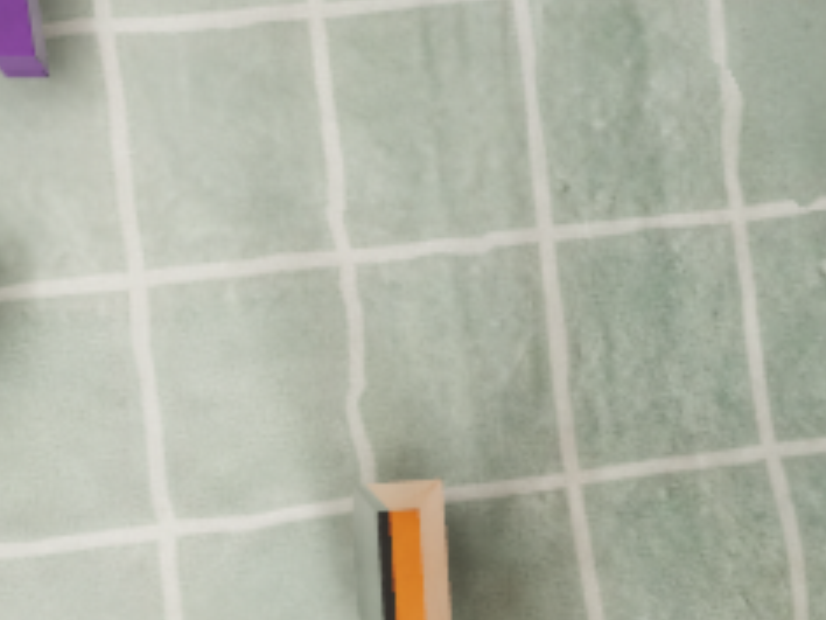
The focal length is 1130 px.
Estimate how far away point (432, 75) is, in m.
0.217
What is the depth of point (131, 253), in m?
0.211
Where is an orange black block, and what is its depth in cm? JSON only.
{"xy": [400, 534], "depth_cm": 16.4}
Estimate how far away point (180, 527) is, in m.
0.213
